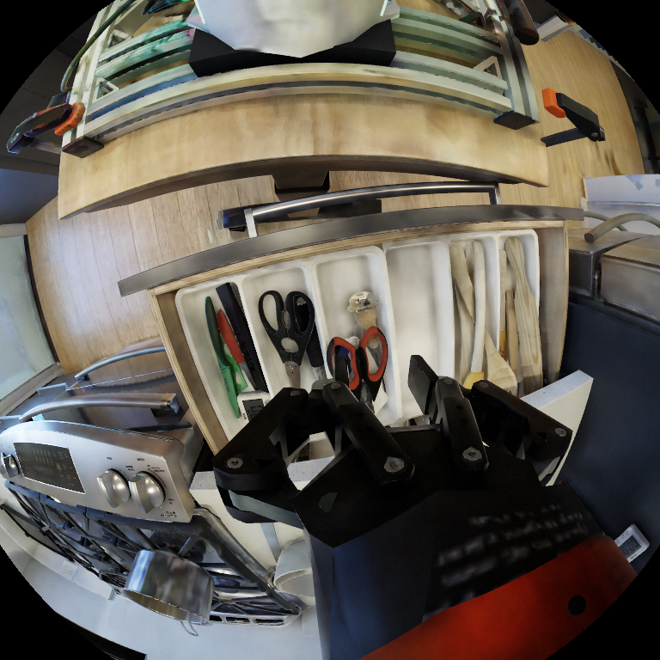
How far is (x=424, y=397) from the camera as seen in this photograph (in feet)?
0.454

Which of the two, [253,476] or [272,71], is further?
[272,71]

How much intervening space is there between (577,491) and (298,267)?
0.700 metres

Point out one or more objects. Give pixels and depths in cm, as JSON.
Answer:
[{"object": "oven door", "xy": [149, 361], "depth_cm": 77.0}, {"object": "range knob", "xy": [154, 491], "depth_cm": 25.8}, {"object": "open kitchen drawer", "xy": [553, 338], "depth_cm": 37.4}, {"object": "cast iron stove grate", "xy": [82, 512], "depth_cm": 26.8}]

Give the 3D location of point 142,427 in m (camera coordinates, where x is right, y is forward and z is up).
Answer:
(-0.322, 0.367, -0.167)

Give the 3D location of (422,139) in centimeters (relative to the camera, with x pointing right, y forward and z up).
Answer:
(9.0, 20.7, 18.5)

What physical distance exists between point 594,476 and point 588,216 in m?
0.786

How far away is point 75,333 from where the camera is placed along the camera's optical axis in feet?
3.503

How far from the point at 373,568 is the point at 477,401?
103 millimetres

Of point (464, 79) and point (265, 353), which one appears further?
point (265, 353)

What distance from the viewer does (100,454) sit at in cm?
27.3

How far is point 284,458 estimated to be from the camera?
0.332ft

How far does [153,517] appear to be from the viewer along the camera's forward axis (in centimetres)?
27.0

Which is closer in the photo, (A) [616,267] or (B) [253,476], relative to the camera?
(B) [253,476]

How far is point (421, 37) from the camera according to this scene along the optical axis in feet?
0.486

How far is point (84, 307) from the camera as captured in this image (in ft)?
3.396

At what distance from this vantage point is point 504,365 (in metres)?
0.391

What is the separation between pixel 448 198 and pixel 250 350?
1.130 meters
